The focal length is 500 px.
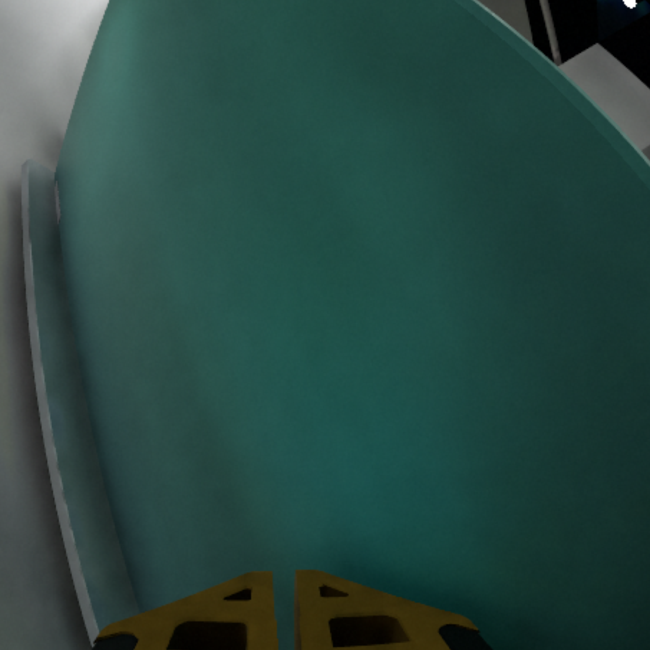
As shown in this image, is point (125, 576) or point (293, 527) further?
point (125, 576)

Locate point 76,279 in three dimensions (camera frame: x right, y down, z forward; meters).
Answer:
(-0.135, -0.026, 0.250)

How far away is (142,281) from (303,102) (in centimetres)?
9.8

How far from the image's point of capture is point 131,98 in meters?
0.185

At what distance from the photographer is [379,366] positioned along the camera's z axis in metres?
0.086

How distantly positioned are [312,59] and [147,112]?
0.100 metres

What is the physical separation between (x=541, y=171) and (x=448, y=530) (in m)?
0.055

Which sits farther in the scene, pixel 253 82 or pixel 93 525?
pixel 93 525

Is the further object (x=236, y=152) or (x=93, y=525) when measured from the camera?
(x=93, y=525)

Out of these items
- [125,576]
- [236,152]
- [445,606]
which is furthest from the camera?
[125,576]

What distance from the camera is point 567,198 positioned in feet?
0.196

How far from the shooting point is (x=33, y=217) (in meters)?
0.273

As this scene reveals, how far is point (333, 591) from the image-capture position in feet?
0.256

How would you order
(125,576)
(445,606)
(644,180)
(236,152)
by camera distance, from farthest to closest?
(125,576) > (236,152) > (445,606) > (644,180)

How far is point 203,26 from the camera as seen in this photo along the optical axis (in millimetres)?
136

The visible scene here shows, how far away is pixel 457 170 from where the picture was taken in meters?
0.073

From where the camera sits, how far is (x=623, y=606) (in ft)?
0.168

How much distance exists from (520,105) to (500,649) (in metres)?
0.081

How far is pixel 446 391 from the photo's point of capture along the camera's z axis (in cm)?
7.5

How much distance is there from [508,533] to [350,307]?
0.047 metres

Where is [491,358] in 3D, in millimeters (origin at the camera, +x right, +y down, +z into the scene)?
(24, 5, 70)

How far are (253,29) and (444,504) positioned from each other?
0.118 meters

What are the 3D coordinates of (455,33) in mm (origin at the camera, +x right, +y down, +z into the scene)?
(22, -47, 70)
